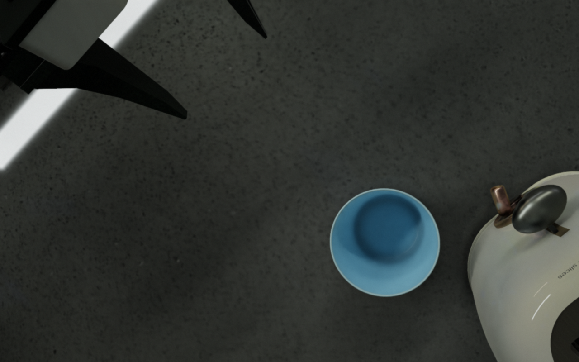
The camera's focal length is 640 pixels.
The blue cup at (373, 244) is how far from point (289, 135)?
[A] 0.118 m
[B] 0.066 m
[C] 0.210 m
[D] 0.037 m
A
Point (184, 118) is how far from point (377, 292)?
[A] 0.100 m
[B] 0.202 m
B
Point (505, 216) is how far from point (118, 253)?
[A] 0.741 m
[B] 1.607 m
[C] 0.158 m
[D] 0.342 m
D
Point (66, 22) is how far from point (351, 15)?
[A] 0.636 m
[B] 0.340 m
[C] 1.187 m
B
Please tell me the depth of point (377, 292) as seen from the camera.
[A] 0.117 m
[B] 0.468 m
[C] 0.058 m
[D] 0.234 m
B
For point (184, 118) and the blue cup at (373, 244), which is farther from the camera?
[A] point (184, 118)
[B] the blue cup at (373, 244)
B
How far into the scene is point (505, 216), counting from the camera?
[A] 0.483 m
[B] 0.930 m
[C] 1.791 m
A
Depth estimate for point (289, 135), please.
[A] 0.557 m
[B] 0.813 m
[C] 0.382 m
A
